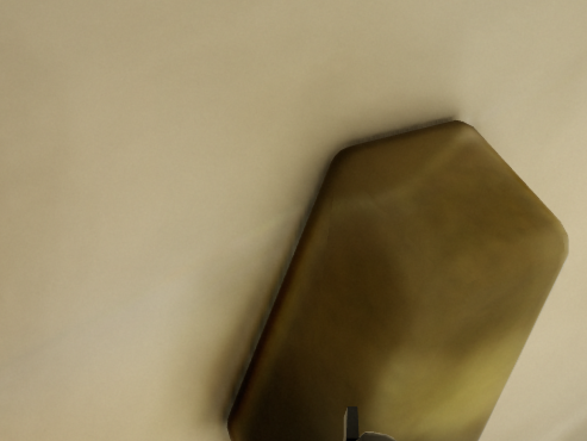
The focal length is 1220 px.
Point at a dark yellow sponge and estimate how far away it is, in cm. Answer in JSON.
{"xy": [414, 237], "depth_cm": 21.2}
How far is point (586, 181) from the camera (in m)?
0.305
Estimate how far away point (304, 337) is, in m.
0.237
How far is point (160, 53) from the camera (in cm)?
18.5
